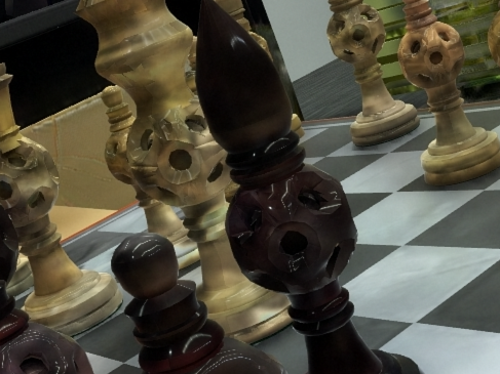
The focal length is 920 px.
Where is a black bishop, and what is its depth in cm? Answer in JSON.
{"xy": [296, 247], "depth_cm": 16.6}
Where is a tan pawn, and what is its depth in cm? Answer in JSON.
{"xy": [446, 158], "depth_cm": 30.6}
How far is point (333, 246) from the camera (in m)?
0.163
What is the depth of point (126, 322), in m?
0.298
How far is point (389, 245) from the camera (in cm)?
27.8
